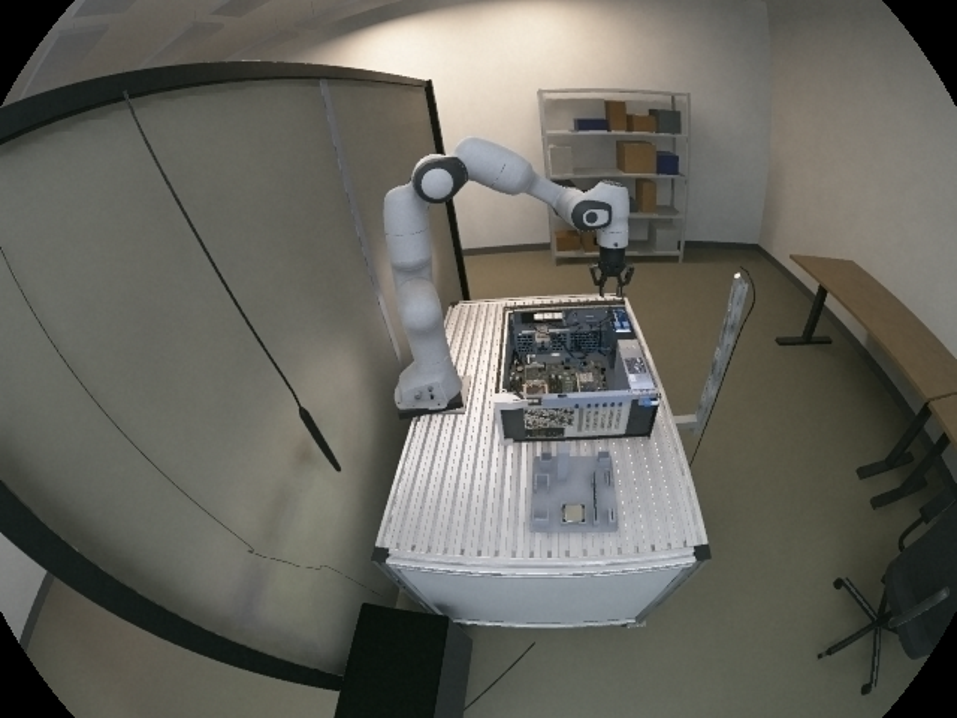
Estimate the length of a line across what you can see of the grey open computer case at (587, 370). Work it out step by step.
Actual size ≈ 41.8 cm
Edge pixels: (496, 375), (650, 368)
Size in pixels = sqrt((650 - 496)^2 + (375 - 368)^2) = 154 px
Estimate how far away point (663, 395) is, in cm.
106.3
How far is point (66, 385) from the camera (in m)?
0.287
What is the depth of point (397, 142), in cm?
156.9
